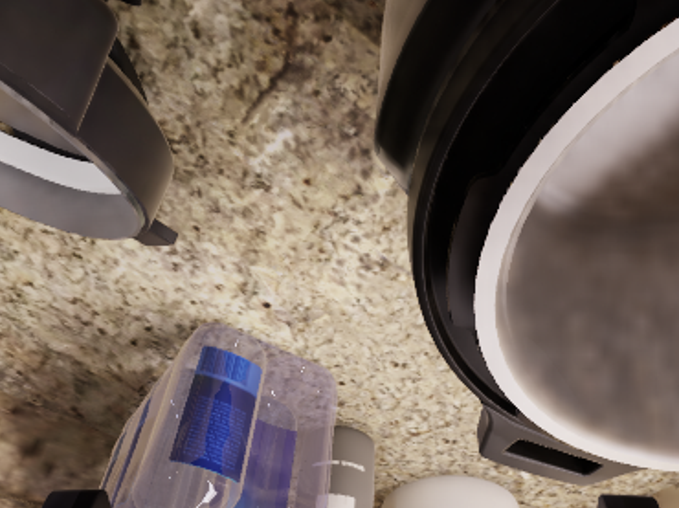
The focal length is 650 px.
How far must the fingertips go to be at the black cooker lid located at column 22, row 55?
1) 187 mm
2) 355 mm
1
In a straight line, how far is pixel column 215, row 191 from the fingertips?
1) 197 mm
2) 341 mm
2
How far forward of the tool tip is pixel column 450, row 48, along the tool axis?
1) 104 mm
2) 154 mm
3) 70 mm
1
Side of pixel column 450, row 48 with respect to the end effector: left or right?
1) left
2) right
2
As the gripper's camera sees it, which way, up or down, to aim at pixel column 450, row 48?
1) down
2) up
2
